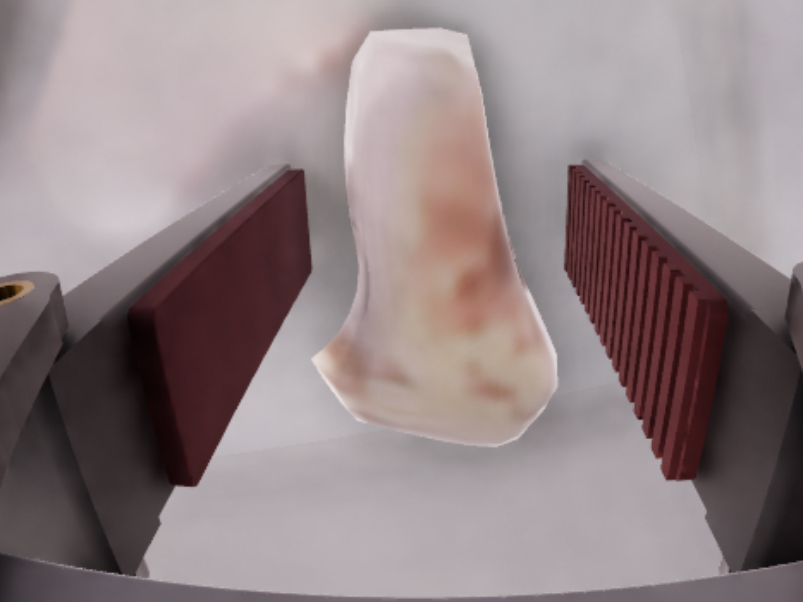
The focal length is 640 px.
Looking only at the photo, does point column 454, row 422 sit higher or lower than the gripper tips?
In the photo, point column 454, row 422 appears lower than the gripper tips.
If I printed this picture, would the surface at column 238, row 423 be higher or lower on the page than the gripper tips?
The surface at column 238, row 423 is lower in the picture.
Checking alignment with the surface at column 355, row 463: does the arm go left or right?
The answer is left.
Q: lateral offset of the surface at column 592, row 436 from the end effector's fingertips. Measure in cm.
Something like 3.8 cm right.
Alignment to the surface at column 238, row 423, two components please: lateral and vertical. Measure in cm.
Correction is 5.4 cm left and 6.0 cm down.
